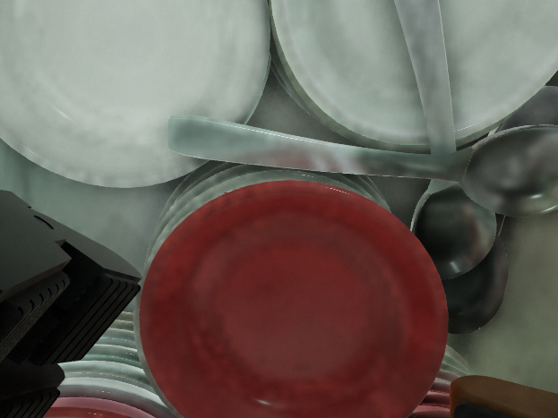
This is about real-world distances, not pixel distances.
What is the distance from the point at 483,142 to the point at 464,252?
2.32 inches

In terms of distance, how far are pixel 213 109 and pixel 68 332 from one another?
0.09 m

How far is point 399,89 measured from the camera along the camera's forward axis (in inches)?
5.90

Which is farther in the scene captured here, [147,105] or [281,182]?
[147,105]

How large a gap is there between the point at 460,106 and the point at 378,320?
7.6cm

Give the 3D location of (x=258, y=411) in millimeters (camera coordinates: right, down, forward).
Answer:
(-7, 70, 156)

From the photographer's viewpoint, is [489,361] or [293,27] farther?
[489,361]

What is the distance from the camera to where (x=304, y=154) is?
134mm

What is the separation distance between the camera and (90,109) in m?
0.15

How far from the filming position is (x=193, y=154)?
0.14 m

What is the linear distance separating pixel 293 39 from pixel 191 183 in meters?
0.06

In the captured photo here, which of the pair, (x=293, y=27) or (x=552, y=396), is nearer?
(x=552, y=396)

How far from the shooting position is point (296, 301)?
0.498ft

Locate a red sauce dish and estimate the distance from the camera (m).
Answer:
[230,330], 0.156 m

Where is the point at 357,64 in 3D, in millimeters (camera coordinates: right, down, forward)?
(25, -46, 146)

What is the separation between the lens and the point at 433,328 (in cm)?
13.7

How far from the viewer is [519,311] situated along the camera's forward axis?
0.18 metres

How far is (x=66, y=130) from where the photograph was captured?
152 millimetres
